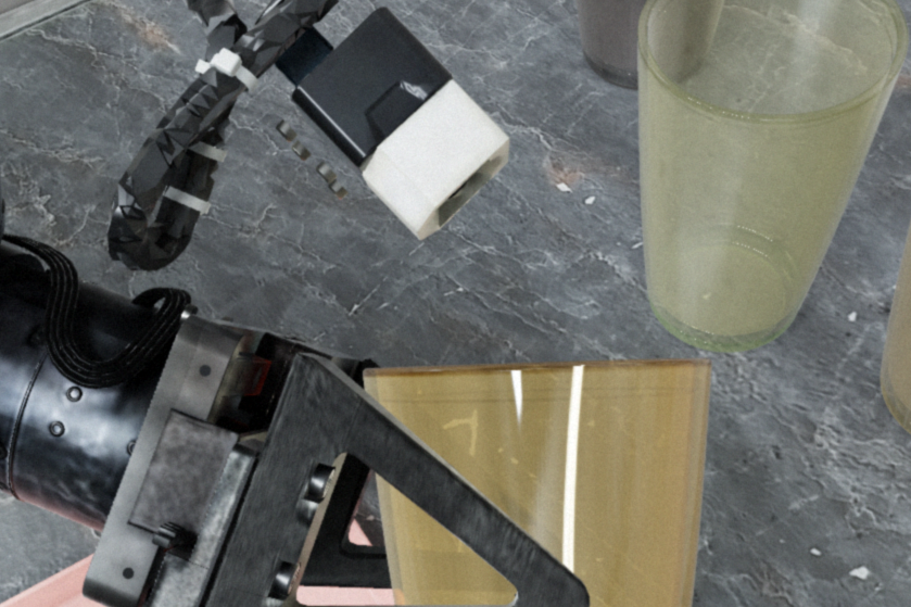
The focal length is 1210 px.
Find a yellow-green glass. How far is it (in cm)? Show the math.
Position in the image: (746, 66)
Endpoints: (638, 102), (854, 187)
Apparent size = √((854 − 638)² + (187 − 102)²) = 232 px
True size ≈ 7.9 cm
Depth = focal length × true size ÷ apparent size = 1210 × 7.9 ÷ 232 = 41.2 cm
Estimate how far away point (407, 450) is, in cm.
24.8
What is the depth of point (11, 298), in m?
0.29
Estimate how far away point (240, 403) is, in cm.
30.9
